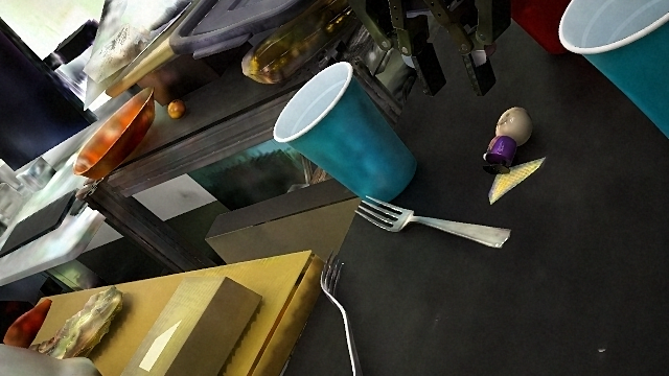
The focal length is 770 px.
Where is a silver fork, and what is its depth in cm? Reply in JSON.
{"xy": [476, 234], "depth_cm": 59.1}
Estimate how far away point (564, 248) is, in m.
0.517
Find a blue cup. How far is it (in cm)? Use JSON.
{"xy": [340, 125], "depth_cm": 67.0}
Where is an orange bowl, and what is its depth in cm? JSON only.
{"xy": [138, 109], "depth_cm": 130.1}
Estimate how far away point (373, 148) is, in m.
0.693
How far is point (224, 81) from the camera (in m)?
1.138
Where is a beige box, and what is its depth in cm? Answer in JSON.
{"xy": [205, 336], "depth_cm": 67.6}
